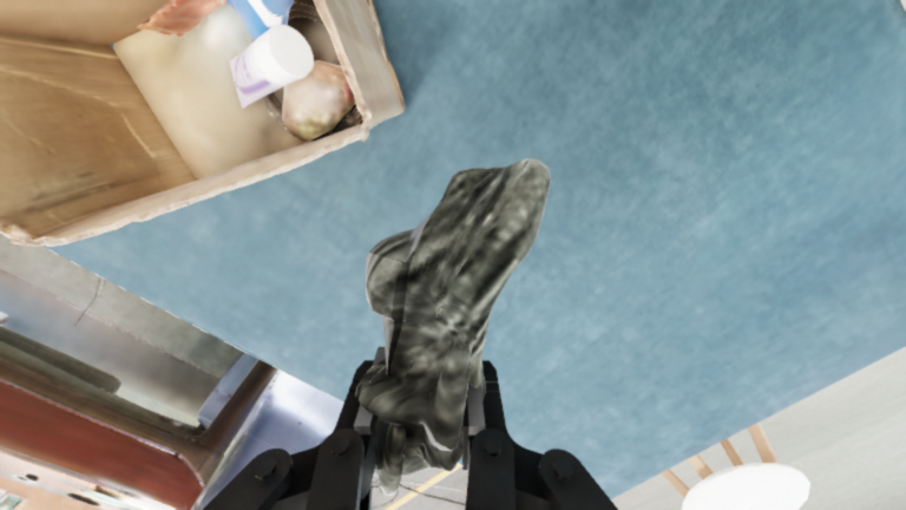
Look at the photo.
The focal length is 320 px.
Distance from the jaw tips to the white capped tube at (257, 83) along the approach axis?
Options: 179 millimeters | 621 millimeters | 333 millimeters | 1158 millimeters
179 millimeters
sideways offset the white capped tube at (257, 83) vs gripper
Options: left: 135 millimeters | right: 135 millimeters
left: 135 millimeters
What's the image-vertical offset of the white capped tube at (257, 83) from the gripper's line in the wrist camera?
Options: up: 107 millimeters | down: 107 millimeters
up: 107 millimeters
